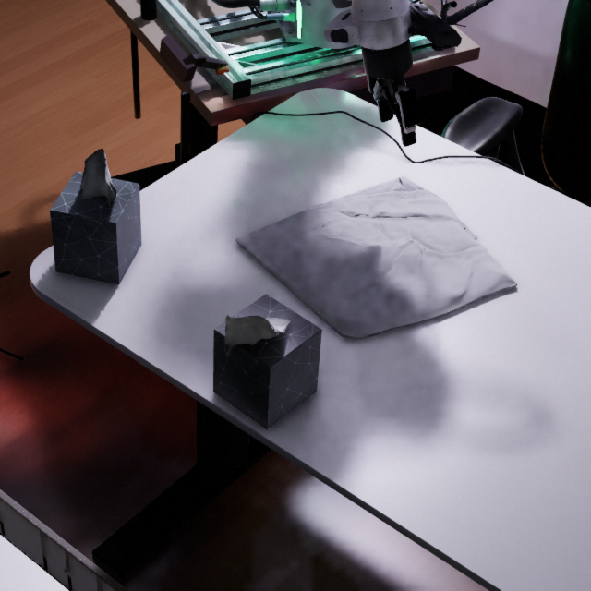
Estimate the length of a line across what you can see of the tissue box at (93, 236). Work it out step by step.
Actual size ≈ 13.6 cm
Opposite edges: (85, 277), (102, 195)
Size in the image = √((102 - 85)² + (277 - 195)²) = 84 px
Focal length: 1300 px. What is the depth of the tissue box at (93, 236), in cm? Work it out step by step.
Distance from the camera = focal length · actual size / size in the image = 1300 · 13.6 / 84 = 210.5 cm
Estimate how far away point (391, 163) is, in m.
2.33
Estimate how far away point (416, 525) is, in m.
1.71
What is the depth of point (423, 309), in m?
2.01
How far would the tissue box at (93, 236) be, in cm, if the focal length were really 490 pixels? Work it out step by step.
Distance from the camera = focal length · actual size / size in the image = 490 · 13.6 / 84 = 79.3 cm
